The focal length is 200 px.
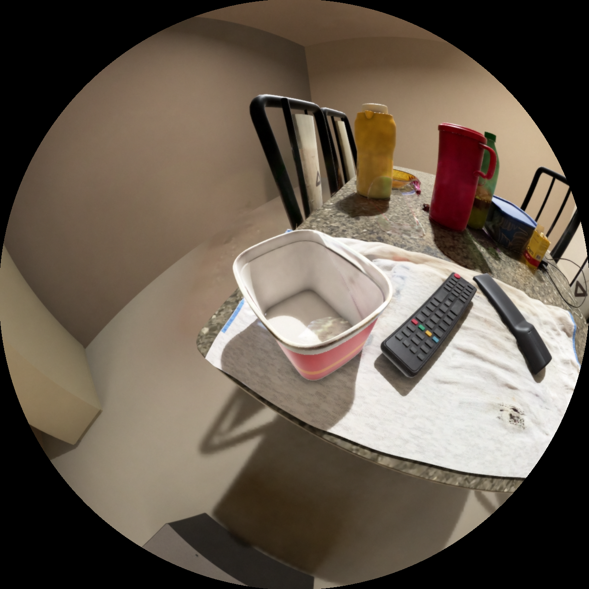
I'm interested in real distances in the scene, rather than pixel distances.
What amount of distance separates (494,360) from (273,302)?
272mm

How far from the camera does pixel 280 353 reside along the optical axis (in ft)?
0.632

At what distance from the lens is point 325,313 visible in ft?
0.720

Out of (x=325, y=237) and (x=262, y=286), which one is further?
(x=262, y=286)

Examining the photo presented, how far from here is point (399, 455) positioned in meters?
0.110

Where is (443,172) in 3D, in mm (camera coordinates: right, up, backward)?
(302, 246, -281)

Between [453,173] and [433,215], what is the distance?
0.112 meters

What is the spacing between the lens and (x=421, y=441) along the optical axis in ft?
0.371

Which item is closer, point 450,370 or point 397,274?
point 450,370

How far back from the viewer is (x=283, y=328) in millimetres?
211

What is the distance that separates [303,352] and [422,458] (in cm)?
13.8

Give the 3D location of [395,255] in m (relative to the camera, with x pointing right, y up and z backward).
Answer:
(0.151, 0.058, -0.274)

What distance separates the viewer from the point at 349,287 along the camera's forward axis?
0.184 metres

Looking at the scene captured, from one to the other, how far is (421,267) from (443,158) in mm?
256

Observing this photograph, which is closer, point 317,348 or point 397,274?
point 317,348

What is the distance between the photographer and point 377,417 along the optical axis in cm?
13.7

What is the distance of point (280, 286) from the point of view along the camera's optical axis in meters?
0.228
